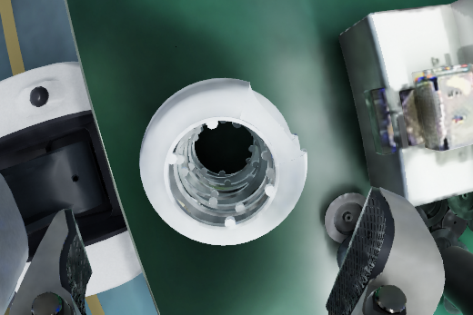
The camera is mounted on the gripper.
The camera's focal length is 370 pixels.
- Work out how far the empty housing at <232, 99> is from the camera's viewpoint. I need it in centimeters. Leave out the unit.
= 13.5
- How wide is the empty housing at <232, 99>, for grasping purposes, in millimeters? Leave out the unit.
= 60
